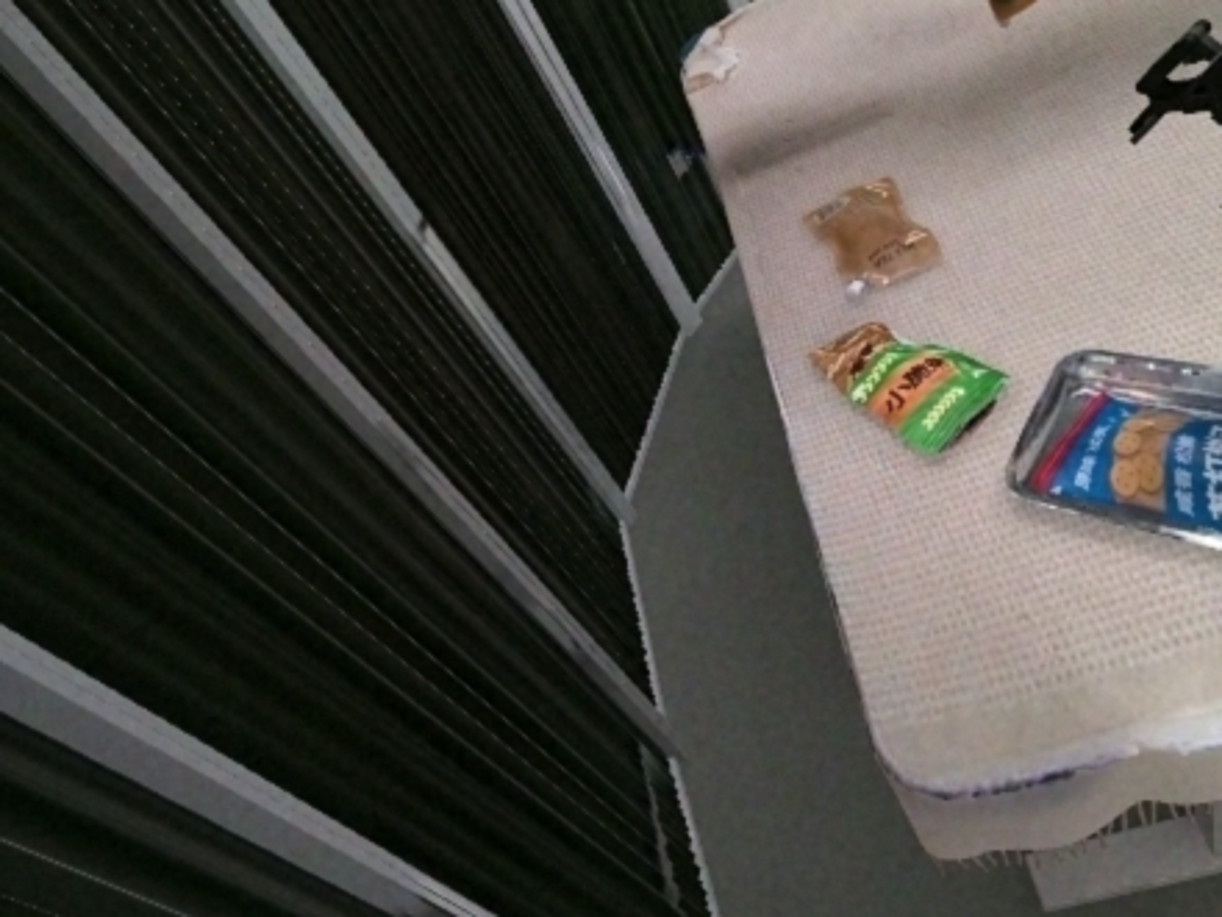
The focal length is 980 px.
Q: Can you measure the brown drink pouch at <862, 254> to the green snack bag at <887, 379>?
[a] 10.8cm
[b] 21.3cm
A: [b]
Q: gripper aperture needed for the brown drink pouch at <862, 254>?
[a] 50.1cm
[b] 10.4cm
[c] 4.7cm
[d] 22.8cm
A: [b]
